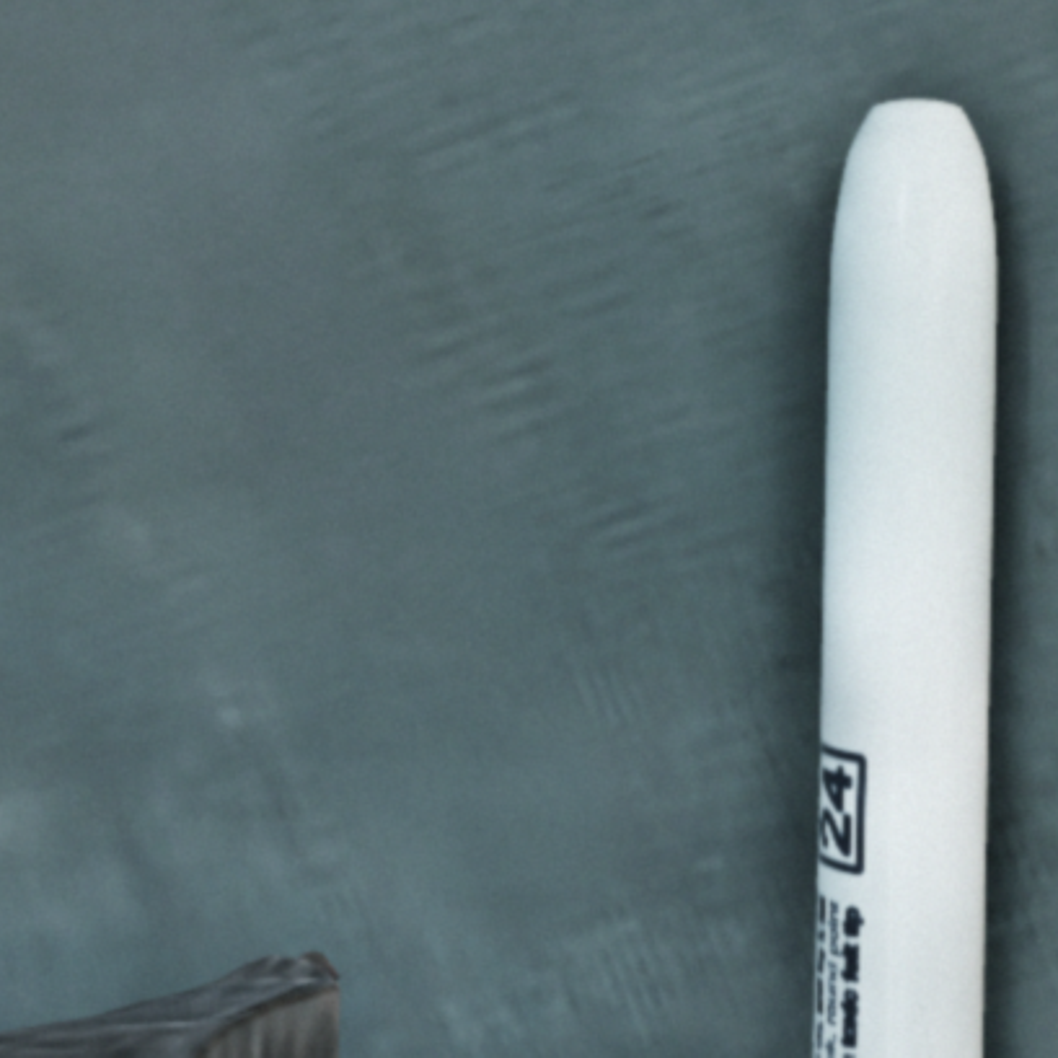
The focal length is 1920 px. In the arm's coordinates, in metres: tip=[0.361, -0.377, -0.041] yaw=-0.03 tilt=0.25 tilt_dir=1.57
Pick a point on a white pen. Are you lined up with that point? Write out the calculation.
White pen: at (878, 862)
Spot straight below the gripper: (790, 827)
Offset right in the picture ≈ 0.006 m
Offset up in the picture ≈ 0.001 m
Picture right, in the arm's axes = (cos(yaw), sin(yaw)) = (cos(-0.03), sin(-0.03)) = (1.000, -0.030)
Picture up, in the arm's axes = (-sin(yaw), cos(yaw)) = (0.030, 1.000)
Move = offset right × picture right + offset up × picture up = 0.006 × (1.000, -0.030) + 0.001 × (0.030, 1.000) = (0.006, 0.001) m
Target = tip + move = (0.361, -0.377) + (0.006, 0.001) = (0.367, -0.376) m
Distance to move = √(0.006² + 0.001²) = 0.006 m
Lined up (within 0.02 m)? 0.006 < 0.02, so yes
